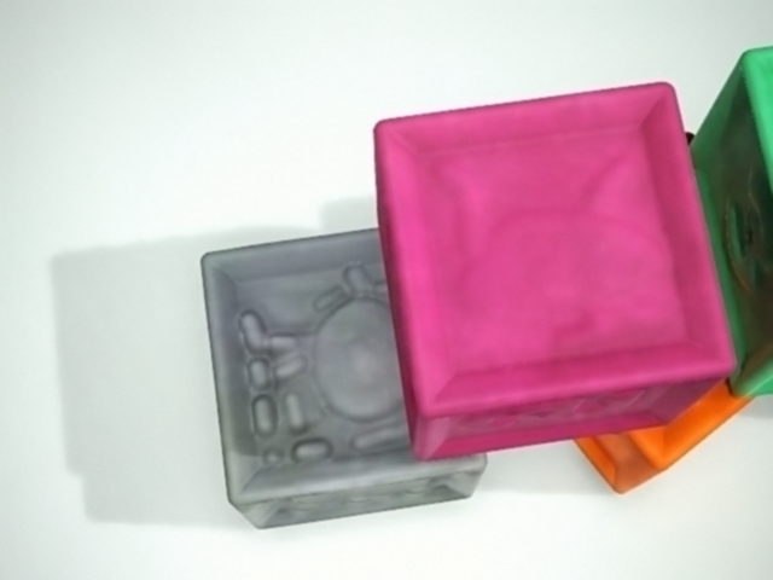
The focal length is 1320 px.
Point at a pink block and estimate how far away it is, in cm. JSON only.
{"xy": [539, 225], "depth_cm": 22.8}
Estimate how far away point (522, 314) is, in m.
0.225
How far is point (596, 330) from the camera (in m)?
0.223
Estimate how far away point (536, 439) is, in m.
0.267
